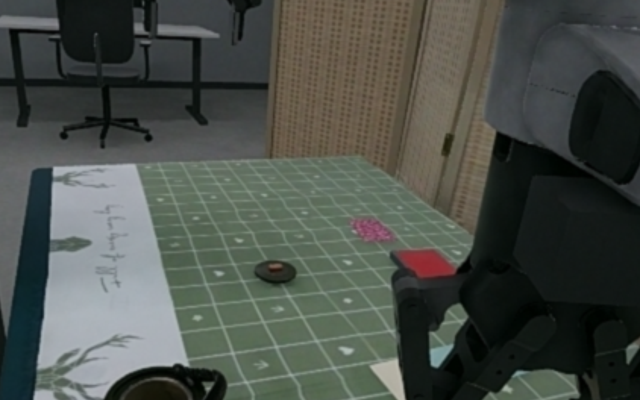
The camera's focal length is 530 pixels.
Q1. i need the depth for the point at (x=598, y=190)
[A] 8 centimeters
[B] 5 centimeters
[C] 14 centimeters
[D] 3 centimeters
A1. C

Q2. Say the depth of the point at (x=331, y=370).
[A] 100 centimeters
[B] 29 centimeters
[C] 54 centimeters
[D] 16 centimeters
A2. C

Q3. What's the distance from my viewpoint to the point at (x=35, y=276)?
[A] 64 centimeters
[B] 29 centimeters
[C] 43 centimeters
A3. A

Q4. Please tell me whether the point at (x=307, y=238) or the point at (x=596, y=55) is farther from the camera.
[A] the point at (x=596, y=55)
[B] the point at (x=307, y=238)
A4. B

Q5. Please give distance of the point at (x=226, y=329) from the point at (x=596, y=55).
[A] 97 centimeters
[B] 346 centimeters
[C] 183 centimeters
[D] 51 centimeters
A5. D

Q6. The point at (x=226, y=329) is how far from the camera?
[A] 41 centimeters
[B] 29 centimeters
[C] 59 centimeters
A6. C

